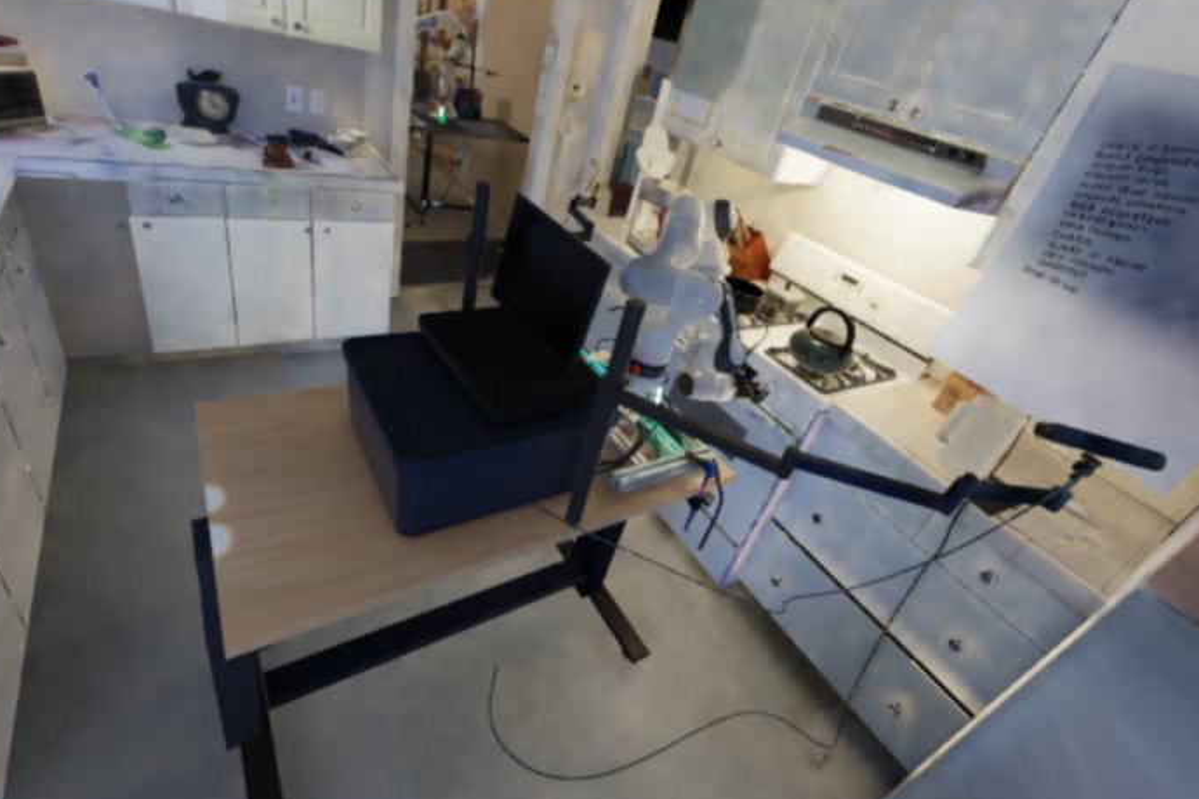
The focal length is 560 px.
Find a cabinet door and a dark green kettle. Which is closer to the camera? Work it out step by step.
Cabinet door: pixel (1041, 46), depth ≈ 147.0 cm
Dark green kettle: pixel (805, 356), depth ≈ 182.5 cm
Comparison: 147.0 < 182.5
Closer to the camera: cabinet door
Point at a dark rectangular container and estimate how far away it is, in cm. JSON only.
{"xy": [450, 482], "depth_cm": 102.1}
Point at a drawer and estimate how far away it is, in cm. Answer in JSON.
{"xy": [900, 704], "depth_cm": 166.2}
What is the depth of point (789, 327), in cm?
221.0
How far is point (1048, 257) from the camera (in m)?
1.502
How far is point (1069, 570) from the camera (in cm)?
131.6
